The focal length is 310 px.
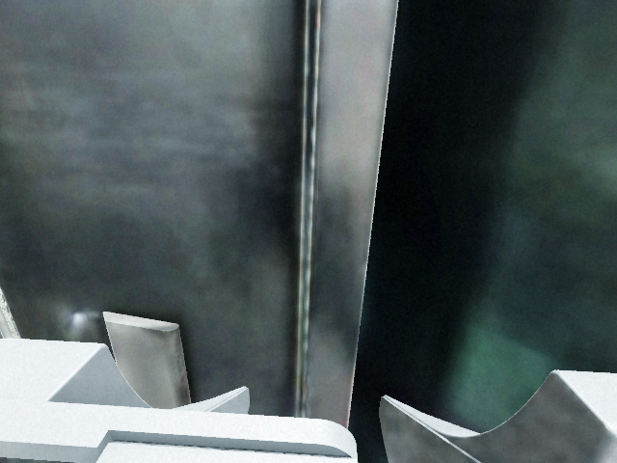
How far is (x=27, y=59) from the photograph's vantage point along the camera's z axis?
0.391 feet

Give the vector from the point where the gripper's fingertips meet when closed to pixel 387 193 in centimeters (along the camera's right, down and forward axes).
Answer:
(4.1, -10.1, 2.5)

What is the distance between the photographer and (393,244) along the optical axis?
0.587 ft

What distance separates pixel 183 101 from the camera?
5.08 inches

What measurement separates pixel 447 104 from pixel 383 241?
0.078 meters

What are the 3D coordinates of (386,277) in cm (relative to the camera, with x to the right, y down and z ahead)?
(4.7, 2.8, 18.9)

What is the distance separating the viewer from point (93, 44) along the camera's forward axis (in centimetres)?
11.9

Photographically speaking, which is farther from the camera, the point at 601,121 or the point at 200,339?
the point at 200,339

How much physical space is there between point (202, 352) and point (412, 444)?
123 mm

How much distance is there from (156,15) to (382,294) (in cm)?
17.7

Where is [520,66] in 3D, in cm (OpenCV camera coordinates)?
(8.2, -6.4, 12.1)

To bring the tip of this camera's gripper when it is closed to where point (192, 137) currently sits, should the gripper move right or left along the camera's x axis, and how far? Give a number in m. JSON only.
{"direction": "left", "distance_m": 0.053}

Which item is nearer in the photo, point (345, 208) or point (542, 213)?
point (345, 208)

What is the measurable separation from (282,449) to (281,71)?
12.9 cm

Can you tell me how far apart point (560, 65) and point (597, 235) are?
0.214 feet

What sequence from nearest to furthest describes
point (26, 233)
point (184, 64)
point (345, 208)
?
1. point (345, 208)
2. point (184, 64)
3. point (26, 233)

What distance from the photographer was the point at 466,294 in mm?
159

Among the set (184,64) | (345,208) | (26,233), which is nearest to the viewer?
(345,208)

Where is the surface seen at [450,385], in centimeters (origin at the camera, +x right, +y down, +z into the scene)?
(8.2, 8.9, 17.9)

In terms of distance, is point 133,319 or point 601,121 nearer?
point 601,121

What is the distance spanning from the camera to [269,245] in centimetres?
15.7

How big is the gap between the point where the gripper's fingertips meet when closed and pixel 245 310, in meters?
0.057

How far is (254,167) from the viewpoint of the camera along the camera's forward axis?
14.2cm

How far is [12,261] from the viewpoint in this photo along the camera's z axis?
159mm

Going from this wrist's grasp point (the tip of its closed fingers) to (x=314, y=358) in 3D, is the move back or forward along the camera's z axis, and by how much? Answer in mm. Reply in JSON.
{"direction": "back", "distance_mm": 22}

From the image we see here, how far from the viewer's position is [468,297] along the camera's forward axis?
159 millimetres

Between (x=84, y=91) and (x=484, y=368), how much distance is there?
0.744 feet
